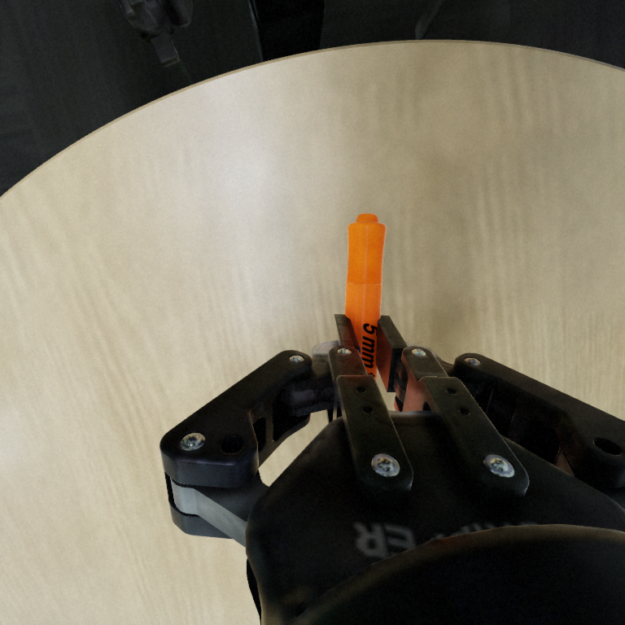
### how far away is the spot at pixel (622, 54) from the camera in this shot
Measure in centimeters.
86.9 cm

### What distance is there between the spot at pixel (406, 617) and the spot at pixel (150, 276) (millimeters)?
219 mm

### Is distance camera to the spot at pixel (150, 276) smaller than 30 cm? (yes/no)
yes

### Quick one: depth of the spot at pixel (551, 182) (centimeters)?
21.6 cm

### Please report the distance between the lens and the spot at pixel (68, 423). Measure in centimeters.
23.4 cm

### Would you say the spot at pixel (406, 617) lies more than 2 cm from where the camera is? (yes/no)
yes

